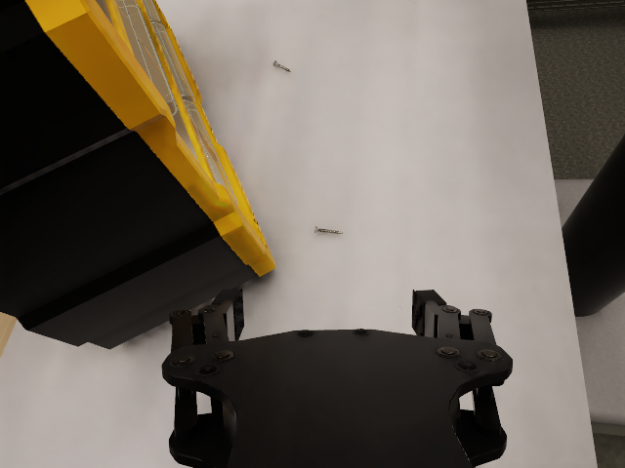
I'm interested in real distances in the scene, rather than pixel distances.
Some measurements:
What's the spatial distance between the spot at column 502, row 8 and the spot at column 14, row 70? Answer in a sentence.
Taking depth into account, the spot at column 502, row 8 and the spot at column 14, row 70 are 489 millimetres apart.
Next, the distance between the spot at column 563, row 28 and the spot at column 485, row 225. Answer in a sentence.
In the real scene, the spot at column 563, row 28 and the spot at column 485, row 225 are separated by 1454 millimetres, point to point.
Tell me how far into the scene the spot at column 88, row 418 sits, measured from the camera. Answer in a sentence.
Along the camera's viewing axis, the spot at column 88, row 418 is 352 millimetres out.
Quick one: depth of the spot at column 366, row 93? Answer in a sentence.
The range from the camera to the spot at column 366, row 93 is 453 millimetres.
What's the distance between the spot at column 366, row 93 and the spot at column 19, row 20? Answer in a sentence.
A straight line from the spot at column 366, row 93 to the spot at column 19, row 20 would be 357 millimetres long.
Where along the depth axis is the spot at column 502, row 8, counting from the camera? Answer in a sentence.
Measured from the camera, the spot at column 502, row 8 is 469 millimetres away.
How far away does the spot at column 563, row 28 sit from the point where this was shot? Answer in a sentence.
The camera depth at the spot at column 563, row 28 is 1432 millimetres.
